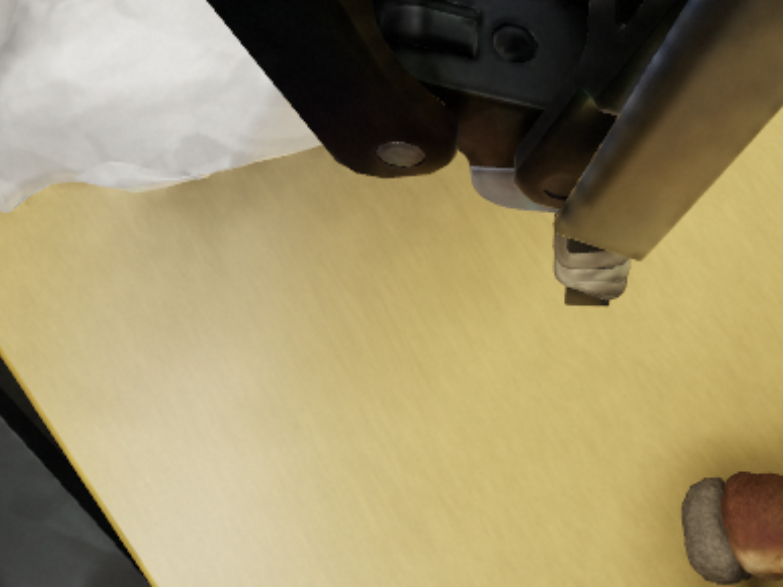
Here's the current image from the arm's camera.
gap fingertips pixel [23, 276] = 292 mm
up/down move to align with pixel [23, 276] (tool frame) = up 77 mm
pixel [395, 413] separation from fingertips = 200 mm
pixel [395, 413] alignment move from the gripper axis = left 82 mm; up 27 mm
